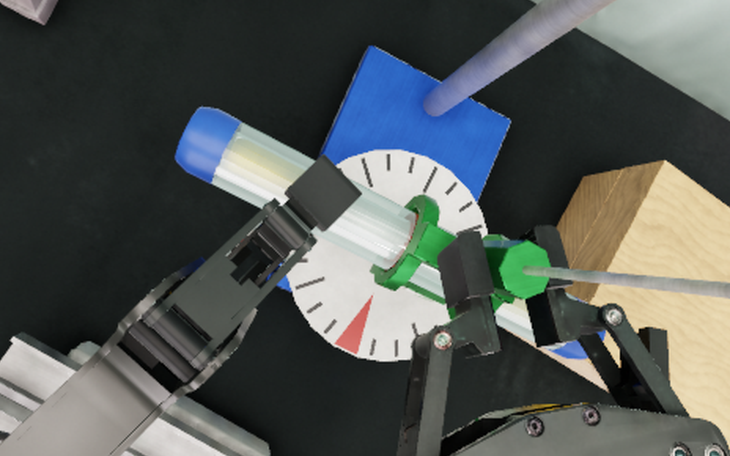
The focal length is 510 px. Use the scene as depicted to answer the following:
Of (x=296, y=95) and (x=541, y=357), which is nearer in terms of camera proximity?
(x=296, y=95)

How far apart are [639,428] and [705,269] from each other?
0.751ft

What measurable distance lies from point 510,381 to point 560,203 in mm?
135

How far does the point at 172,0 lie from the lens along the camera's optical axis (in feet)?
1.044

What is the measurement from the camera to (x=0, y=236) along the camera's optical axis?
29.2cm

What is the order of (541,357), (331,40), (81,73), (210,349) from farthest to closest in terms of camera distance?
(541,357) → (331,40) → (81,73) → (210,349)

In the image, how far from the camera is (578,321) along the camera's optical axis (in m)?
0.144

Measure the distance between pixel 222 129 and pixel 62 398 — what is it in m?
0.091

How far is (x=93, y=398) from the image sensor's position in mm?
136

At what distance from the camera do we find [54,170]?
300 mm

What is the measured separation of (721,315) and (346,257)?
237mm

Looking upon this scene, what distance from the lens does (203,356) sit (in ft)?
0.408

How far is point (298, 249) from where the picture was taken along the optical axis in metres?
0.145

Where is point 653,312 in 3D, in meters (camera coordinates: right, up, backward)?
(0.171, -0.050, -0.303)

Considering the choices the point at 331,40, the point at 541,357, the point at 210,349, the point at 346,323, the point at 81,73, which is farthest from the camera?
the point at 541,357

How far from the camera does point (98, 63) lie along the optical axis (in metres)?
0.307

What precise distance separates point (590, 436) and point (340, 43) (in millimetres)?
287

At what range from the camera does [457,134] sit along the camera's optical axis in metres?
0.336

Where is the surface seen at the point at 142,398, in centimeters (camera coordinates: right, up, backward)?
(-6.2, -4.8, -13.8)

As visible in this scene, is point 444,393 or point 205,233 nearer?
point 444,393

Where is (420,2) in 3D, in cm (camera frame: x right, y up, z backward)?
(3.8, 15.5, -35.5)

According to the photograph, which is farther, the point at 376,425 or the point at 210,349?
the point at 376,425

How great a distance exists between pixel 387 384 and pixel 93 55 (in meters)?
0.280
